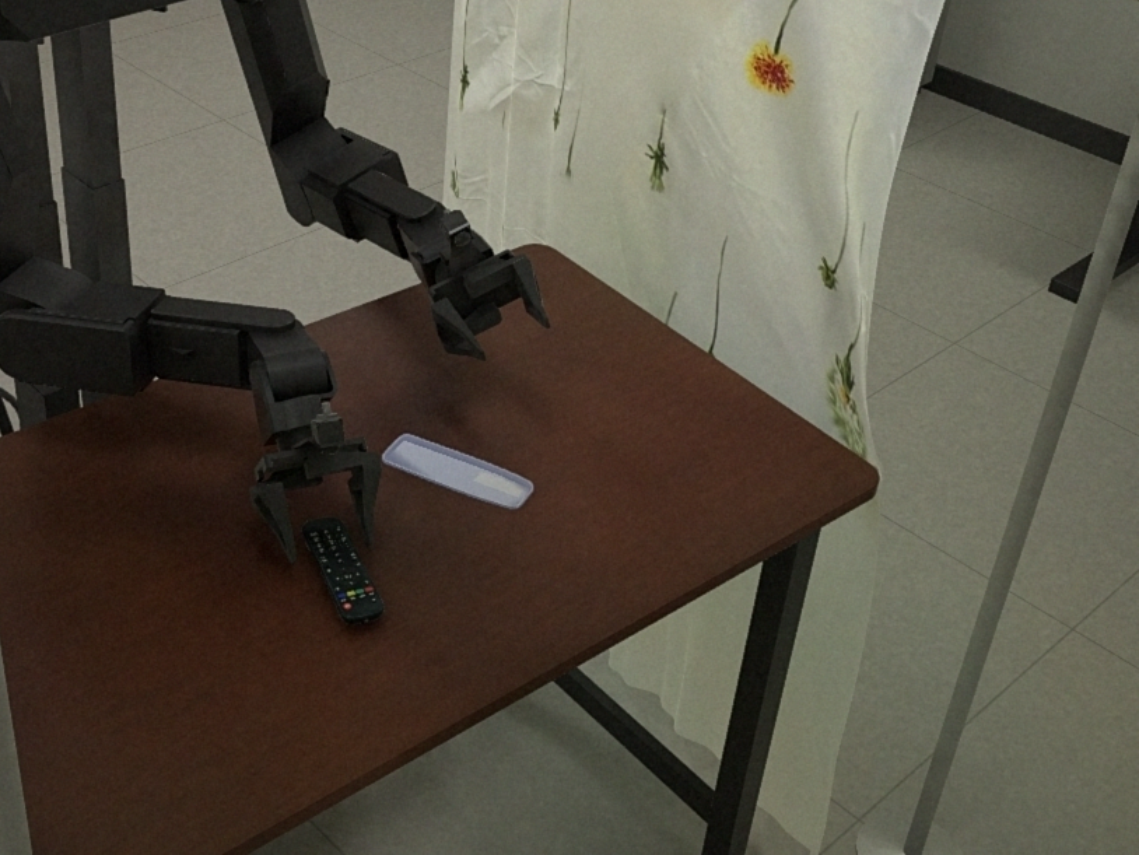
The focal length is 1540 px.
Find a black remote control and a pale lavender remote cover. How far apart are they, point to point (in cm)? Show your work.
Black remote control: pixel (335, 557), depth ≈ 147.8 cm
Pale lavender remote cover: pixel (454, 465), depth ≈ 162.2 cm
Gap across the image ≈ 13.9 cm
Depth gap = 162.2 - 147.8 = 14.4 cm
Distance = sqrt(gap across the image^2 + depth gap^2) = sqrt(13.9^2 + 14.4^2) = 20.0 cm
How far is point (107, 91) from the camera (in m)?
1.816
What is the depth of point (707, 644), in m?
2.135
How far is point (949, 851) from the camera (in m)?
2.136
